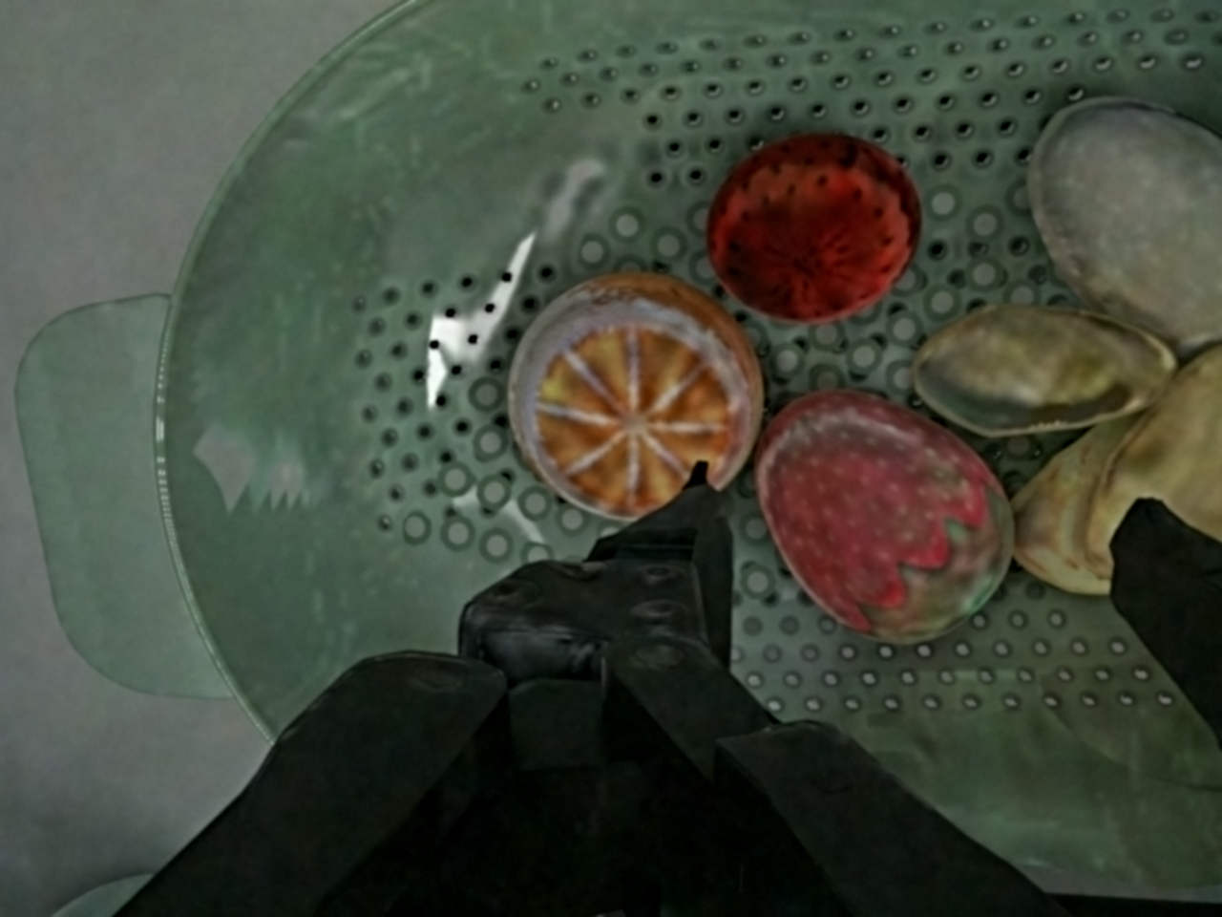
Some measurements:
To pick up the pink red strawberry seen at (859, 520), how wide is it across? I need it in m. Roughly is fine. 0.06 metres.
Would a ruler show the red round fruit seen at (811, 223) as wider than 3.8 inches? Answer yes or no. No.
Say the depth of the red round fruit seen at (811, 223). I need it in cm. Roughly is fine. 24 centimetres.
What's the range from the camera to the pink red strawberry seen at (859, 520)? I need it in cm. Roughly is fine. 26 centimetres.
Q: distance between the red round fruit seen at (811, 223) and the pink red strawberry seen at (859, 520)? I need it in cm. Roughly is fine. 6 centimetres.
